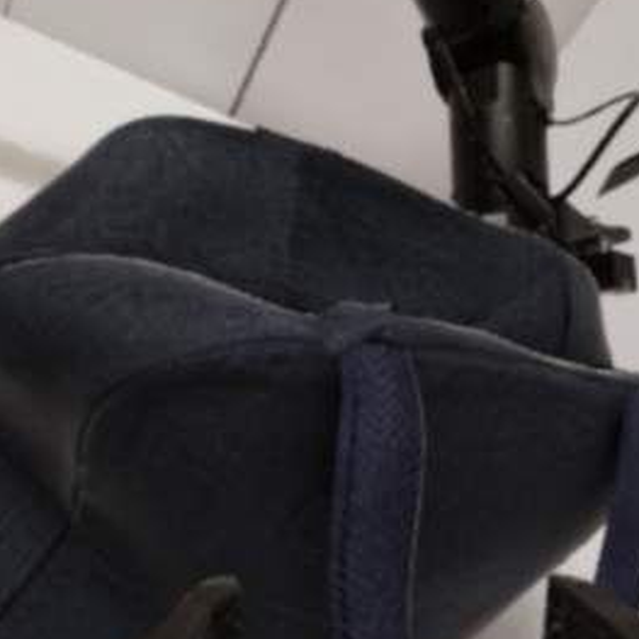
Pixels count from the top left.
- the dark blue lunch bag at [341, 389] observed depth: 13.9 cm
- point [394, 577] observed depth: 13.1 cm
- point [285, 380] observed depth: 12.9 cm
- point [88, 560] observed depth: 18.1 cm
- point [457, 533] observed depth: 18.1 cm
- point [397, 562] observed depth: 13.2 cm
